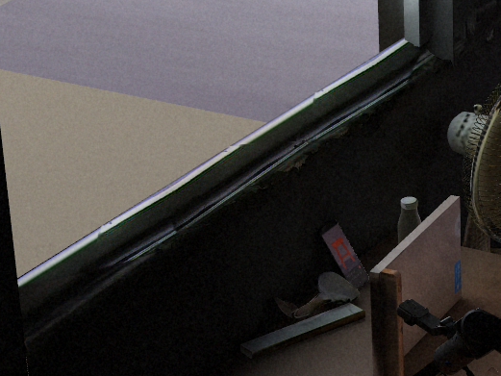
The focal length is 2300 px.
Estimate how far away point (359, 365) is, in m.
4.72
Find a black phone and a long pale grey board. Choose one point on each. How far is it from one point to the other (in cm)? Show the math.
Black phone: at (335, 251), depth ~ 500.6 cm
Long pale grey board: at (280, 342), depth ~ 480.0 cm
Offset in the image plane ~ 23.3 cm
Depth offset = 500.6 - 480.0 = 20.6 cm
Straight-line distance = sqrt(offset in the image plane**2 + depth offset**2) = sqrt(23.3**2 + 20.6**2) = 31.1 cm
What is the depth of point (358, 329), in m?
4.86
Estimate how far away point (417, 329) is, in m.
4.78
